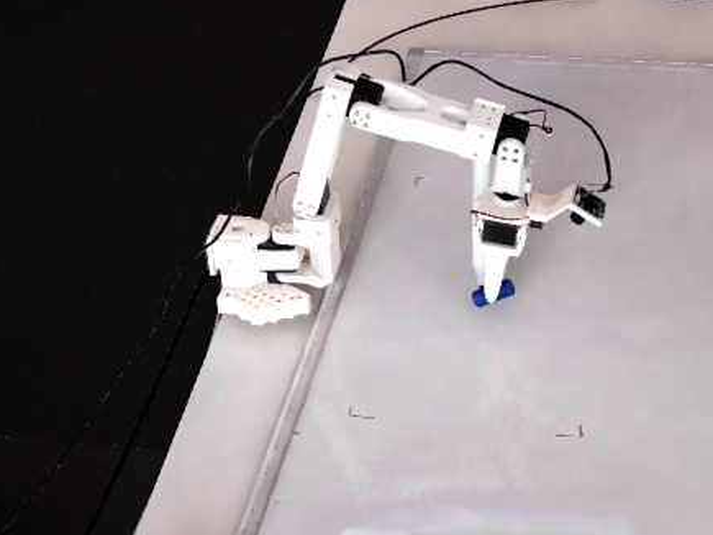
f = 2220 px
> depth check: the spot at pixel (643, 276) beyond the spot at pixel (271, 145)? (yes/no)
No
> Need depth of the spot at pixel (413, 365) from the camera.
It's 6.6 feet away.
> How far does the camera sit from the spot at pixel (25, 271)?
It's 11.5 feet away.
> What's the depth of the spot at pixel (394, 219) in this frame?
Approximately 7.3 feet.
